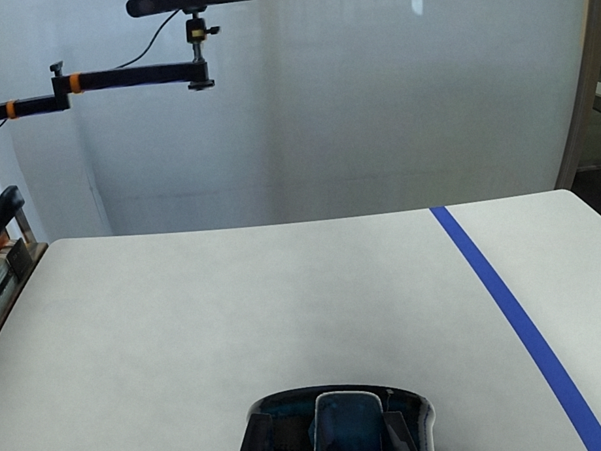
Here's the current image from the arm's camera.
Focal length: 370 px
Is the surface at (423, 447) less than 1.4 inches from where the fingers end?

No

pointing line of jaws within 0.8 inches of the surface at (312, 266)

Yes

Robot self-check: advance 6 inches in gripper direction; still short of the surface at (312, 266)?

Yes

